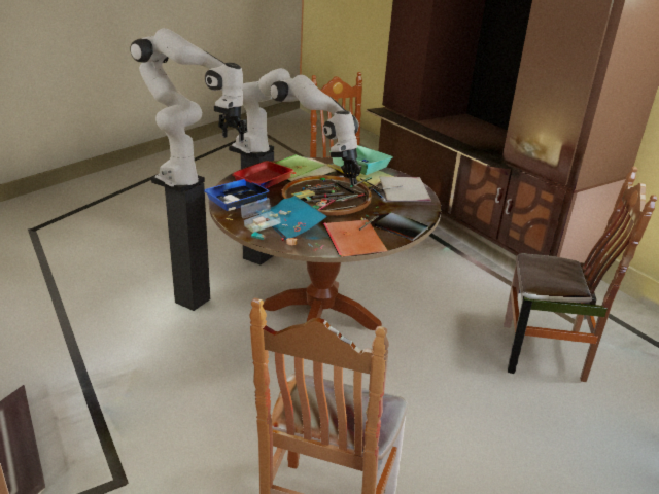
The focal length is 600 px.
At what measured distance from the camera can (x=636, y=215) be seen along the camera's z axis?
8.532 ft

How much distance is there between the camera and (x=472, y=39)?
4.204m

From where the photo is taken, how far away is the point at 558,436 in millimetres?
2657

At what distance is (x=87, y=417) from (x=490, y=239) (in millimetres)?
2598

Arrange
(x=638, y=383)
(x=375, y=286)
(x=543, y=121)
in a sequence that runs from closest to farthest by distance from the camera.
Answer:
1. (x=638, y=383)
2. (x=543, y=121)
3. (x=375, y=286)

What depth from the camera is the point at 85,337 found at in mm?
3067

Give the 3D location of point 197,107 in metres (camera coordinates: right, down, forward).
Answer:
(-0.643, -0.678, 2.912)

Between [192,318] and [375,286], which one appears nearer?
[192,318]

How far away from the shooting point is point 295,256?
2.471 m

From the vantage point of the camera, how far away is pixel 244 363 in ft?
9.707

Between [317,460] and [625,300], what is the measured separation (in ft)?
7.512

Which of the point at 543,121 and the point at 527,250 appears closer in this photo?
the point at 543,121

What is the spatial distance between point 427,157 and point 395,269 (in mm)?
925

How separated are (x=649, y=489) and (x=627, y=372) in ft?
2.500

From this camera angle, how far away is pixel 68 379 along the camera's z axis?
2.793 metres

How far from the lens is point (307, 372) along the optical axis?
293.3 centimetres

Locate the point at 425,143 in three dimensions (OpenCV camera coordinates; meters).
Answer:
(0.682, -0.733, 4.245)
